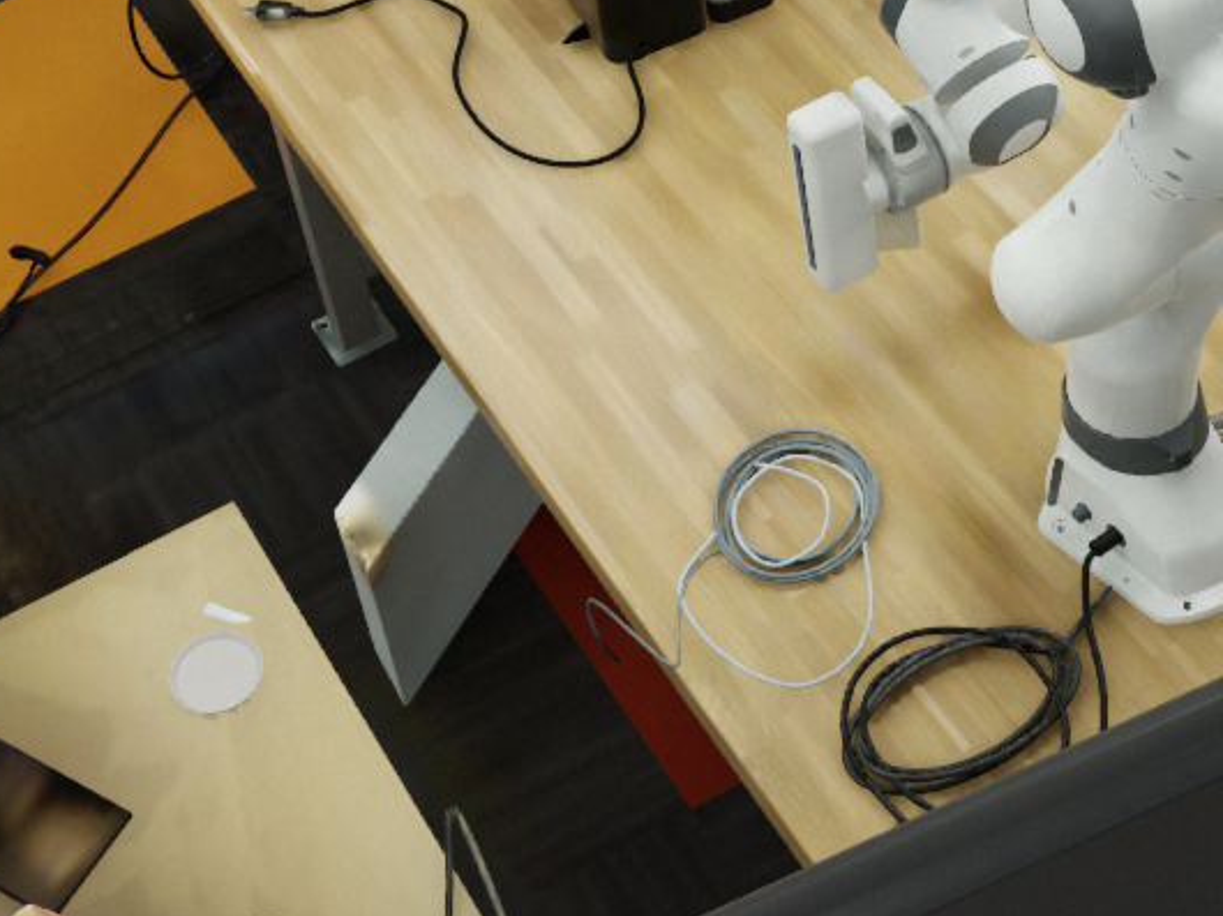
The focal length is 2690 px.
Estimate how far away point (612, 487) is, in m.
2.525
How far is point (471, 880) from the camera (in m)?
3.098
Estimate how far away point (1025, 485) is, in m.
2.459
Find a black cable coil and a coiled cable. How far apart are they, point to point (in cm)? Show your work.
Black cable coil: at (981, 767), depth ≈ 225.3 cm
Coiled cable: at (806, 444), depth ≈ 251.4 cm
Gap in the image plane ≈ 27.4 cm
Depth gap = 251.4 - 225.3 = 26.1 cm
Total distance = √(gap in the image plane² + depth gap²) = √(27.4² + 26.1²) = 37.8 cm
